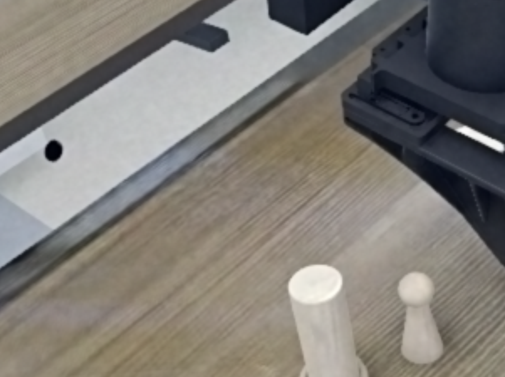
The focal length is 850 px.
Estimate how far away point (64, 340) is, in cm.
58.0
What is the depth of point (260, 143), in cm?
70.3
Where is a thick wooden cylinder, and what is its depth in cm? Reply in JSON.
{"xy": [322, 327], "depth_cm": 44.1}
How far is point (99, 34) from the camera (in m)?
0.61
